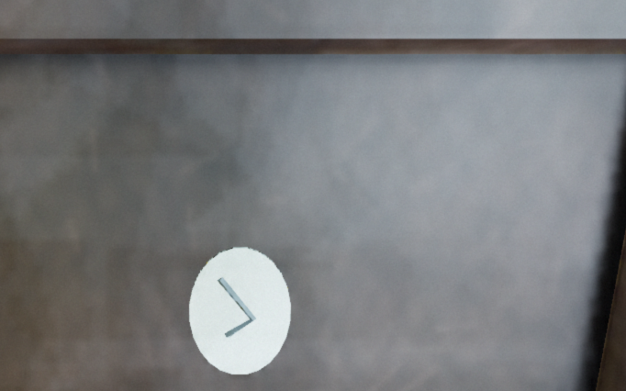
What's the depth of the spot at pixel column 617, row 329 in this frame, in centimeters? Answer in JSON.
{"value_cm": 7}
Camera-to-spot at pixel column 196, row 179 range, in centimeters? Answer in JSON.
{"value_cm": 7}
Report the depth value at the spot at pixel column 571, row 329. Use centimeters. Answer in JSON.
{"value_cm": 8}
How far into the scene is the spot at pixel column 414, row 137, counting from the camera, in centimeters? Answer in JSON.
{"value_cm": 7}
